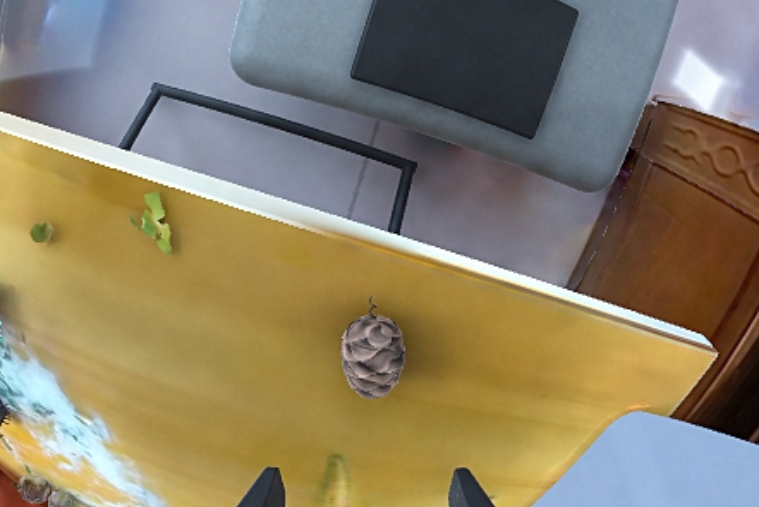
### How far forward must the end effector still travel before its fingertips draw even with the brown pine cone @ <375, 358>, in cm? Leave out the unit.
3.9

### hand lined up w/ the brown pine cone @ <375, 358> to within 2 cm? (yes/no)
Yes

